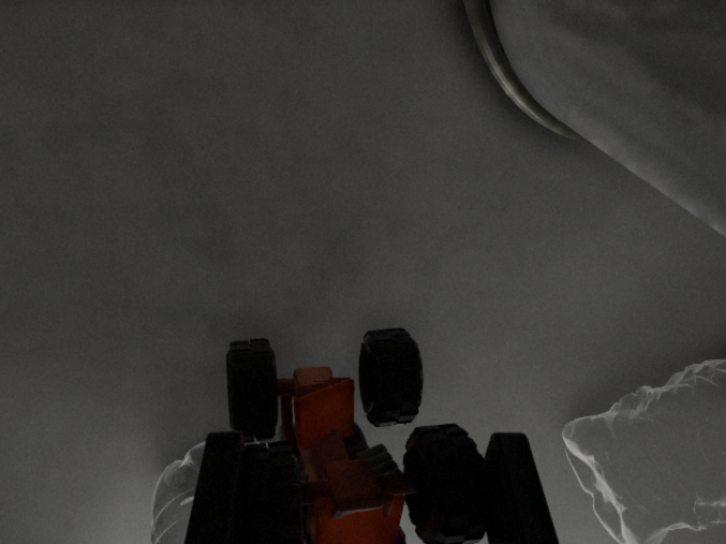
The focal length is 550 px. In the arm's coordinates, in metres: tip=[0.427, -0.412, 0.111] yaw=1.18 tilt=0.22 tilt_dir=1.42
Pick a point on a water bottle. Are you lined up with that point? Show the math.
Water bottle: at (660, 486)
Where the gripper would land: (310, 276)
Gap right in the picture ~ 0.128 m
Gap up in the picture ~ -0.087 m
Picture right, in the arm's axes = (cos(yaw), sin(yaw)) = (cos(1.18), sin(1.18)) = (0.381, 0.925)
Picture up, in the arm's axes = (-sin(yaw), cos(yaw)) = (-0.925, 0.381)
Move = gap right * picture right + gap up * picture up = 0.128 * (0.381, 0.925) + (-0.087) * (-0.925, 0.381) = (0.129, 0.085) m
New position = tip + move = (0.427, -0.412) + (0.129, 0.085) = (0.556, -0.327) m
Length of the move = sqrt(0.129**2 + 0.085**2) = 0.154 m
Lined up (within 0.02 m)? 0.154 >= 0.02, so no
